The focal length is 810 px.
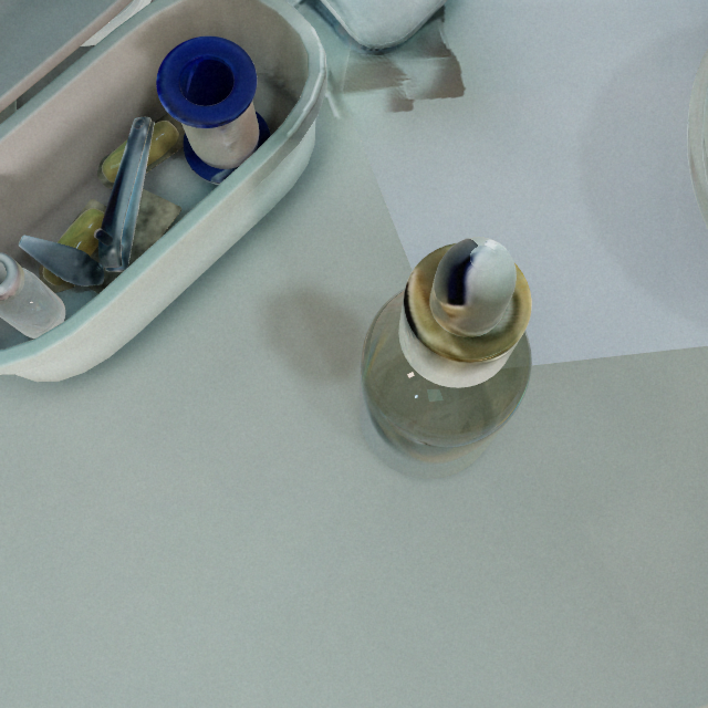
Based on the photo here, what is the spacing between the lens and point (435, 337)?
0.518ft

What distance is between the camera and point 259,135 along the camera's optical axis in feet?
0.894

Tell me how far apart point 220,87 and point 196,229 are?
5.7 cm

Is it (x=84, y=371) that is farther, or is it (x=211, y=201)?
(x=84, y=371)

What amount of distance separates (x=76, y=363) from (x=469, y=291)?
0.149m

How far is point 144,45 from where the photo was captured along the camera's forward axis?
255mm

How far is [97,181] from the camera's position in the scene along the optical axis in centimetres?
27.5

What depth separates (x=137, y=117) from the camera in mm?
269

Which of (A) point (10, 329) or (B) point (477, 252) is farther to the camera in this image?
(A) point (10, 329)

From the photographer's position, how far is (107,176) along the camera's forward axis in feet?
0.885

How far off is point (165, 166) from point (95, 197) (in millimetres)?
26

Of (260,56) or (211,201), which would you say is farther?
(260,56)

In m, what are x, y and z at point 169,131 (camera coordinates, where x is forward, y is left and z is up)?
(0.271, 0.062, 0.075)

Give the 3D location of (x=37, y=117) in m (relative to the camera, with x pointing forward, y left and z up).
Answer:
(0.242, 0.095, 0.071)

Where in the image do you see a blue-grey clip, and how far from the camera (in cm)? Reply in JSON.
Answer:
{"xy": [129, 189], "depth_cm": 25.7}

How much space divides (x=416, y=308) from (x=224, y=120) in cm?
10.9

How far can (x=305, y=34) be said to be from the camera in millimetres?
245

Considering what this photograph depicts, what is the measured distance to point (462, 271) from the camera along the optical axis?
5.56 inches
